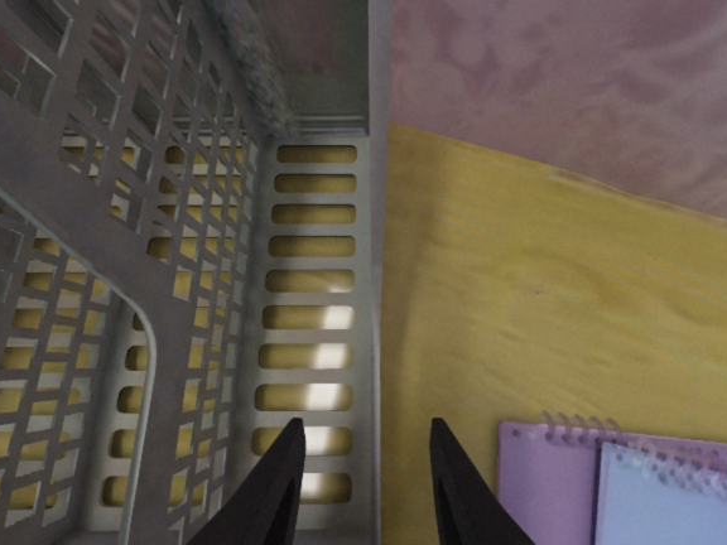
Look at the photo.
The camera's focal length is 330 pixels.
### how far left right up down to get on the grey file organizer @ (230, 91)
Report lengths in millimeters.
78 left and 96 up

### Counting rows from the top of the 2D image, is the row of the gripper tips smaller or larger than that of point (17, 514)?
smaller

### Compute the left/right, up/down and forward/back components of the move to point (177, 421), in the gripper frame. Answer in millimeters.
78 left, 24 down and 22 forward

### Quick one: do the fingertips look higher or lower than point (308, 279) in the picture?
lower

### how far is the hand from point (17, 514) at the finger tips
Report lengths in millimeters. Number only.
218

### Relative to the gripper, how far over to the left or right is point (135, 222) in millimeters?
159 left

